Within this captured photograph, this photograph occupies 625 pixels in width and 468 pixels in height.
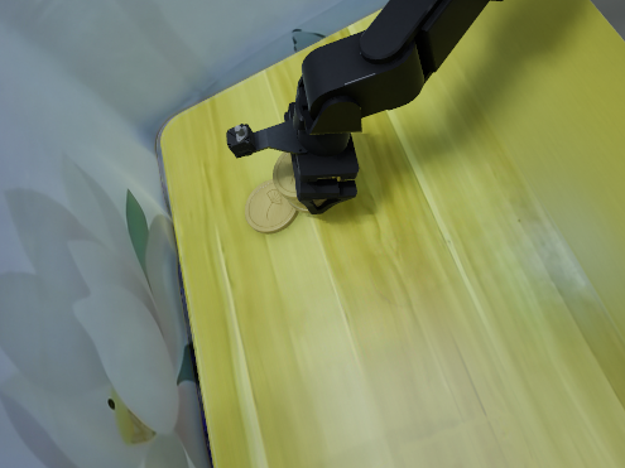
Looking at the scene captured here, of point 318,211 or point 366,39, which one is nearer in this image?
point 366,39

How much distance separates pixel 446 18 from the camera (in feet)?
1.807

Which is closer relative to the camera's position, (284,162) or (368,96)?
(368,96)

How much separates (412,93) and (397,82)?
29 mm

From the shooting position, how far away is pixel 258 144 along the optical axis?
25.19 inches

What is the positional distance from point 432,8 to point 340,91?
11.1 centimetres

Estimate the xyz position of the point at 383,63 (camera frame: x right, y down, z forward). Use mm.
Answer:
(64, -155, 536)

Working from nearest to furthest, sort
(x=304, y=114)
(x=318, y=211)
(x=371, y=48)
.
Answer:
(x=371, y=48) → (x=304, y=114) → (x=318, y=211)

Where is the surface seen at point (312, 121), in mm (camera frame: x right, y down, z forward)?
(0, -115, 598)

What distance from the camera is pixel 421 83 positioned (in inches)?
22.74

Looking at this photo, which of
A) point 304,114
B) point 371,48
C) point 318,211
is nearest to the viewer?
point 371,48

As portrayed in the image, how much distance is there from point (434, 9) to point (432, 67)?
0.059 m

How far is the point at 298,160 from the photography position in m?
0.634

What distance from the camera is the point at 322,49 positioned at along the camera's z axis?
0.570m

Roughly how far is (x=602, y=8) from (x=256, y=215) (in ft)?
4.234

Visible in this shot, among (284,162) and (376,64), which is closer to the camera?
(376,64)

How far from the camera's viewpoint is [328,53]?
1.854ft

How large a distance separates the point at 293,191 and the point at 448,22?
25.3cm

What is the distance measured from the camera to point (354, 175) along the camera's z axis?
641 mm

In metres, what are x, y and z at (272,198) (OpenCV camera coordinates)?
(-0.053, -0.047, 0.766)

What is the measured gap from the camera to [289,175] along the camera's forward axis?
70.8cm

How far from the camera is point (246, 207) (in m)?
0.774

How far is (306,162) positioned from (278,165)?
3.62 inches
